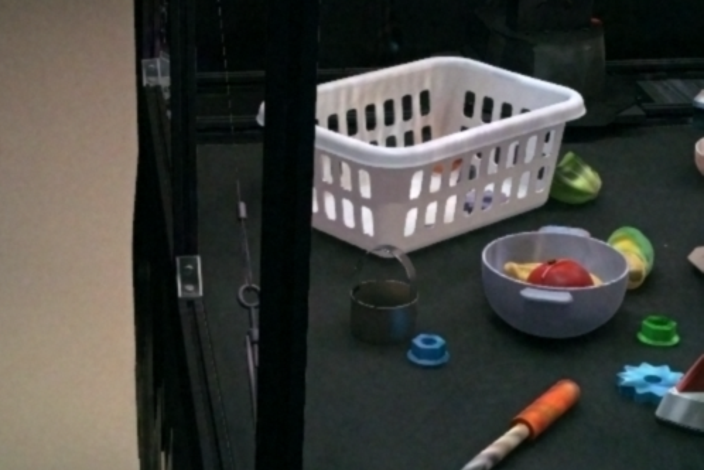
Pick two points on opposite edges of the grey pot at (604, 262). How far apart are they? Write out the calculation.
True size ≈ 11.3 cm
Edge pixels: (483, 282), (627, 282)
Size in pixels = 627 - 483 = 144 px
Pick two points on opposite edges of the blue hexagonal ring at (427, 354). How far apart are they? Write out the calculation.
True size ≈ 2.8 cm
Edge pixels: (409, 349), (445, 349)
Size in pixels = 445 - 409 = 36 px
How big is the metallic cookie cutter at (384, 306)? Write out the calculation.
True size ≈ 8.0 cm
Edge pixels: (384, 244), (384, 345)
Size in pixels = 345 - 244 = 101 px
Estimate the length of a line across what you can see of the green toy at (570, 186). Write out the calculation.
True size ≈ 4.4 cm
Edge pixels: (559, 200), (589, 165)
Size in pixels = sqrt((589 - 559)^2 + (200 - 165)^2) = 46 px
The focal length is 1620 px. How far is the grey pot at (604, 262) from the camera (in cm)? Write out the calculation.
Distance = focal length * true size / size in pixels = 1620 * 11.3 / 144 = 127.1 cm
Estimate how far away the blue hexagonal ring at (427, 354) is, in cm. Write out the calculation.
Distance = focal length * true size / size in pixels = 1620 * 2.8 / 36 = 126.0 cm
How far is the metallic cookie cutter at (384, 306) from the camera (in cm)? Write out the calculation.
Distance = focal length * true size / size in pixels = 1620 * 8.0 / 101 = 128.3 cm
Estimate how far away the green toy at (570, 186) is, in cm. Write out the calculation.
Distance = focal length * true size / size in pixels = 1620 * 4.4 / 46 = 155.0 cm
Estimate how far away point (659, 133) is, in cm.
177.9
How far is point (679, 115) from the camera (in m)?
1.811
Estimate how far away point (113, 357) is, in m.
2.971
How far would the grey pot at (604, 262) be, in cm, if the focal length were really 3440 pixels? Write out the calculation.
Distance = focal length * true size / size in pixels = 3440 * 11.3 / 144 = 269.9 cm
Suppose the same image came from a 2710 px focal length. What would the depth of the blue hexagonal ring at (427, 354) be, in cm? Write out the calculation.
Distance = focal length * true size / size in pixels = 2710 * 2.8 / 36 = 210.8 cm
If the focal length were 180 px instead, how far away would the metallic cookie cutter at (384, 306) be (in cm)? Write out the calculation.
Distance = focal length * true size / size in pixels = 180 * 8.0 / 101 = 14.3 cm
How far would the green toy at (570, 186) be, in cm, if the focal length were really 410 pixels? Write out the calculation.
Distance = focal length * true size / size in pixels = 410 * 4.4 / 46 = 39.2 cm
